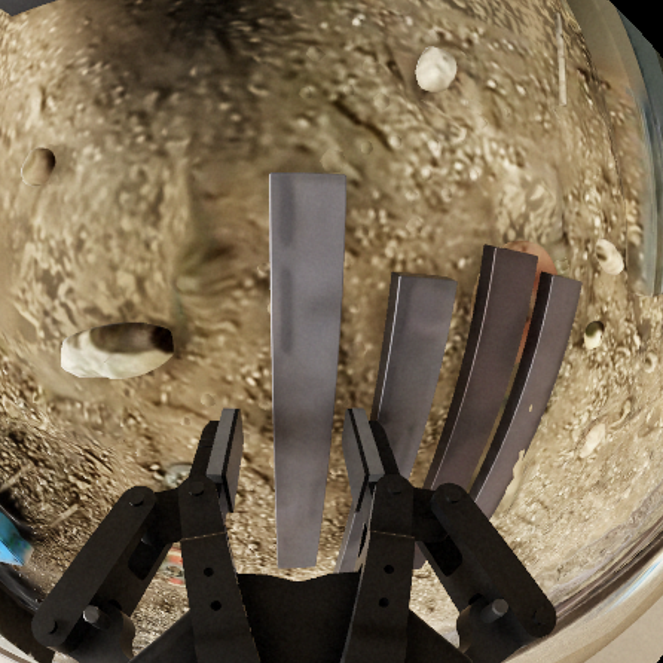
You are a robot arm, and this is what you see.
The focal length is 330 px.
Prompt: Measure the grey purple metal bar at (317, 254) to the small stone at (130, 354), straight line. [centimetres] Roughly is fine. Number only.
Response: 8

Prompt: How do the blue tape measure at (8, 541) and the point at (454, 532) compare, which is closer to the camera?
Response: point at (454, 532)

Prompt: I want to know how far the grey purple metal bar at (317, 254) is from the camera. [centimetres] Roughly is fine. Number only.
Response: 11

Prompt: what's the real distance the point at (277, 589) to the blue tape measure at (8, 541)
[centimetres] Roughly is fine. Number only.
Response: 26

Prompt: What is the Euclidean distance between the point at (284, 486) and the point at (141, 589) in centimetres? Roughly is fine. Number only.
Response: 8

